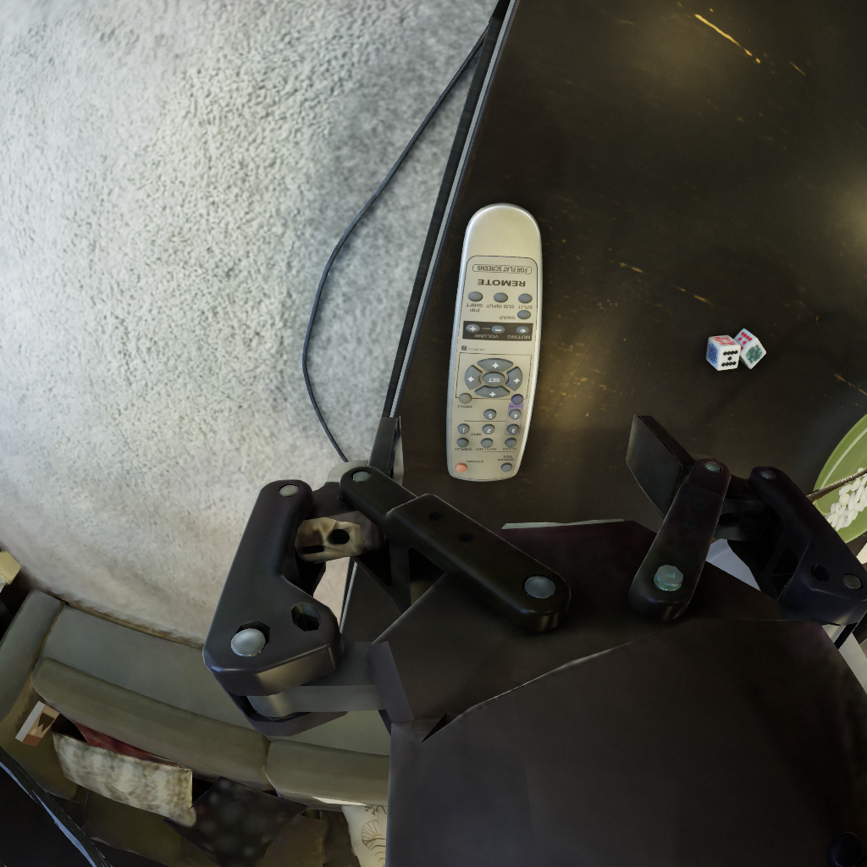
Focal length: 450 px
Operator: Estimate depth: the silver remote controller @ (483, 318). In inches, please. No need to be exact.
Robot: 8 inches
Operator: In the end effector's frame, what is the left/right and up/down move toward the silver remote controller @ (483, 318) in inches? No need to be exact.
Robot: left 0 inches, then up 1 inch
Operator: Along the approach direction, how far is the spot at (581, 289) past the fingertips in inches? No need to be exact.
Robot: 3 inches
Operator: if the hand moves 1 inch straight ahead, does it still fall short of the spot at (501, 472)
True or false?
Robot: true
